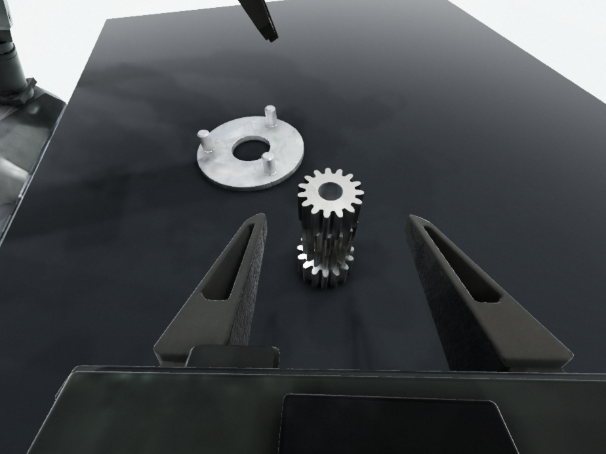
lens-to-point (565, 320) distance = 8.7 in
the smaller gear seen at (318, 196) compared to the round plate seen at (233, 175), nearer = The smaller gear
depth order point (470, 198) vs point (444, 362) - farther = Point (470, 198)
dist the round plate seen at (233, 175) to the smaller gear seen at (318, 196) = 7.2 in
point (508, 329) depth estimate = 2.5 in
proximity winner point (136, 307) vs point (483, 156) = Point (136, 307)
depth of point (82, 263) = 10.4 in
